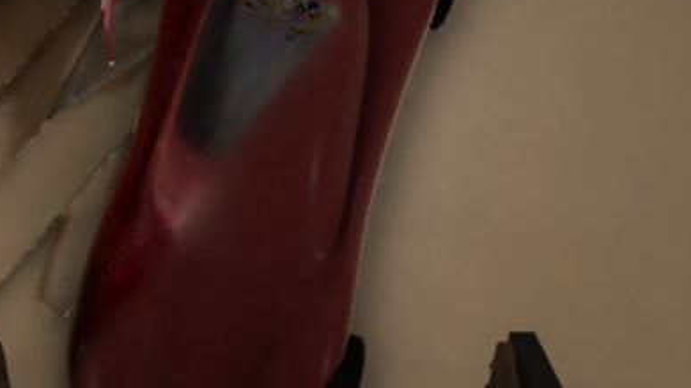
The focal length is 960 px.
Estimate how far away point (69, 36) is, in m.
0.264
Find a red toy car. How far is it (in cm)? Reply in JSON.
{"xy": [287, 137], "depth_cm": 21.9}
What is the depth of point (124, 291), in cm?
23.4
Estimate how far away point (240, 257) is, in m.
0.231
